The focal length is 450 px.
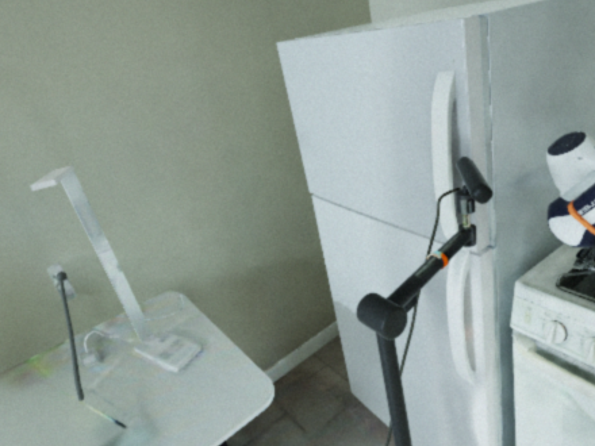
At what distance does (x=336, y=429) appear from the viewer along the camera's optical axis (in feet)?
6.261

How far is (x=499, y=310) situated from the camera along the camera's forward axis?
1100 mm

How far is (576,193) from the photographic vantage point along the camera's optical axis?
69.4 centimetres

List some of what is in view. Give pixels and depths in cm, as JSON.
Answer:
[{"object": "desk lamp", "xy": [160, 353], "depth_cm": 140.1}]

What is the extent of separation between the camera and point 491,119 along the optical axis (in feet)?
2.945

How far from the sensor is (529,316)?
1.029m

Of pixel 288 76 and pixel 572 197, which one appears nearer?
pixel 572 197

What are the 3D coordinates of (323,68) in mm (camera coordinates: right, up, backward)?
(75, 418, -1195)

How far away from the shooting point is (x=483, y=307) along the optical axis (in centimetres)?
105.3

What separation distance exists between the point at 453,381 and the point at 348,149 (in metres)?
0.733

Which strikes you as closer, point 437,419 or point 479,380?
point 479,380

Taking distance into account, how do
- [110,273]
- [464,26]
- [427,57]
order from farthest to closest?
[110,273] → [427,57] → [464,26]

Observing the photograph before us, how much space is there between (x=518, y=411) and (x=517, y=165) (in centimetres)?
68.8

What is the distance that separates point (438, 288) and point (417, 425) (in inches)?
25.82

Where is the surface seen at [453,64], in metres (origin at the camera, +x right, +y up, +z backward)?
(0.305, 0.310, -0.835)

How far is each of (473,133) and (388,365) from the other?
515 mm

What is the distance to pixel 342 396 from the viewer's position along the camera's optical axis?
6.746 feet

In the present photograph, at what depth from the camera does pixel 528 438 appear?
1194mm
